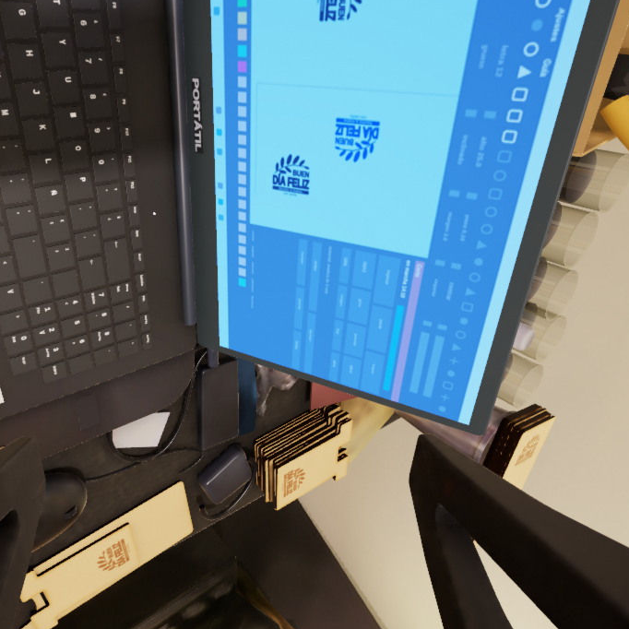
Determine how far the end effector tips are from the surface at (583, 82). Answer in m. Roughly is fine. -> about 0.25 meters
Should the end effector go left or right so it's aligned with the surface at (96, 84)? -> left
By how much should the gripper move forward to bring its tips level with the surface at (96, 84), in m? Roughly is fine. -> about 0.26 meters
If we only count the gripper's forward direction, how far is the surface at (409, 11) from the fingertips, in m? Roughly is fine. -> about 0.22 meters
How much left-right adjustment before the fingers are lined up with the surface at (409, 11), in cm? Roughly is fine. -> right 9 centimeters
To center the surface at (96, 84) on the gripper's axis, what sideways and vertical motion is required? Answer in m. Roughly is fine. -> left 0.08 meters, then up 0.05 meters
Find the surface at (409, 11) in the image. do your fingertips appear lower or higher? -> lower
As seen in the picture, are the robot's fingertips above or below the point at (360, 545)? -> above
